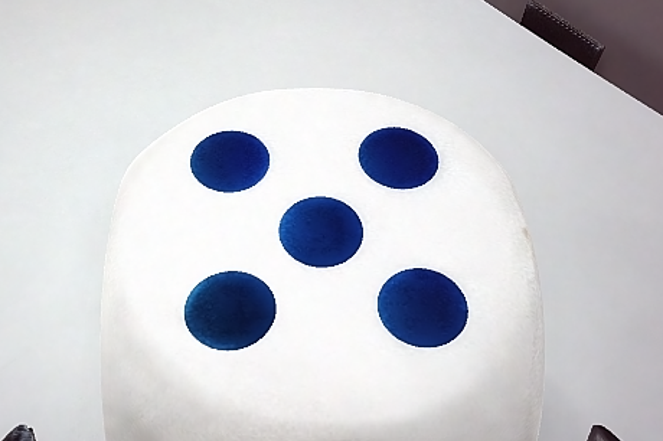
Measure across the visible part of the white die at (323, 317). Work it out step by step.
Actual size ≈ 7.8 cm
Edges: (100, 317), (543, 317)
Size in the image = 543 − 100 = 443 px
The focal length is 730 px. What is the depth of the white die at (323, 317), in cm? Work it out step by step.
Distance = focal length × actual size ÷ size in the image = 730 × 7.8 ÷ 443 = 12.9 cm
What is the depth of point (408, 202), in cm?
13.9
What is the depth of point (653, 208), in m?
0.239
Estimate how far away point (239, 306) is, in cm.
12.8
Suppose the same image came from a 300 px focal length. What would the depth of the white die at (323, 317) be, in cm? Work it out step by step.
Distance = focal length × actual size ÷ size in the image = 300 × 7.8 ÷ 443 = 5.3 cm
